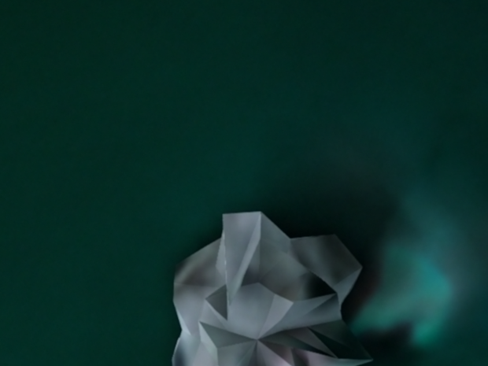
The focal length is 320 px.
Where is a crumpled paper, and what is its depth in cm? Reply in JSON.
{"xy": [243, 320], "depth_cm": 11.2}
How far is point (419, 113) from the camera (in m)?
0.16
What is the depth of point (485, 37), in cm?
15.7
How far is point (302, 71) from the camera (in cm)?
15.7
